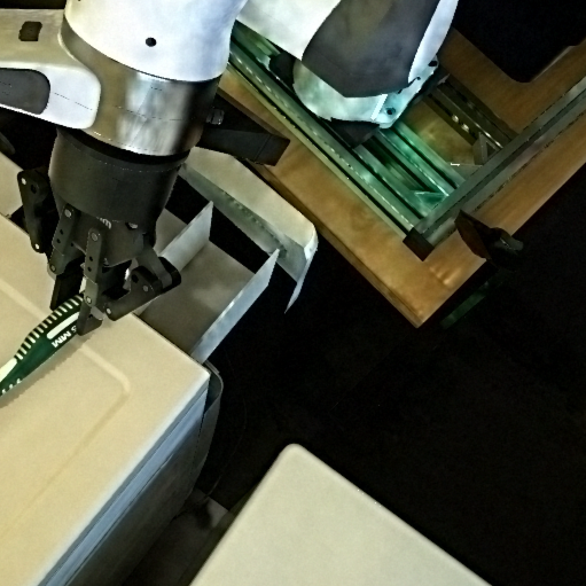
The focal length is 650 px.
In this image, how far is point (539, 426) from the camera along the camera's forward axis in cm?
166.8

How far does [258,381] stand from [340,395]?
206mm

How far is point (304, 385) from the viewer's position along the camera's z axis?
160.1 centimetres

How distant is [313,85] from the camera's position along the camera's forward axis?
33.65 inches

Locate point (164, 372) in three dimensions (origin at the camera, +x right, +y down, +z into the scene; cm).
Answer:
(-10.3, 6.4, 51.7)

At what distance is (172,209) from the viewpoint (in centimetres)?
162.3

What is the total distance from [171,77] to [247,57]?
628mm

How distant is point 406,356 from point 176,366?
111.4 cm

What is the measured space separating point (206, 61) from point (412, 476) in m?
1.388

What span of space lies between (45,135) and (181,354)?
144.7cm

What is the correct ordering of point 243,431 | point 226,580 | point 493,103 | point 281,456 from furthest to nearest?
point 243,431
point 493,103
point 281,456
point 226,580

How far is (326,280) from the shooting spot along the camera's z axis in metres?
1.730

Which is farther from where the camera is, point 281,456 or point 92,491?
point 281,456

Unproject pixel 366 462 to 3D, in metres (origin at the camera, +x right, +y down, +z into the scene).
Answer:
(0.176, 0.407, 1.550)

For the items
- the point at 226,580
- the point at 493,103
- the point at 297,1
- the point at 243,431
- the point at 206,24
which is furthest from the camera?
the point at 243,431

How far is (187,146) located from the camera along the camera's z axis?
367mm

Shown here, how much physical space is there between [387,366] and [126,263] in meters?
1.168

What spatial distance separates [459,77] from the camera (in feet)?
3.324

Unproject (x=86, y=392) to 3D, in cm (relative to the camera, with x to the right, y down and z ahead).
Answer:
(-16.1, 7.8, 50.2)

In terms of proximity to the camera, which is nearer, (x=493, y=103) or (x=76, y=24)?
(x=76, y=24)

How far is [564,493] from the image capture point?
1.606 m

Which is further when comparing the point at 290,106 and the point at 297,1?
the point at 290,106

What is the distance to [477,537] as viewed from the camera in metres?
1.525
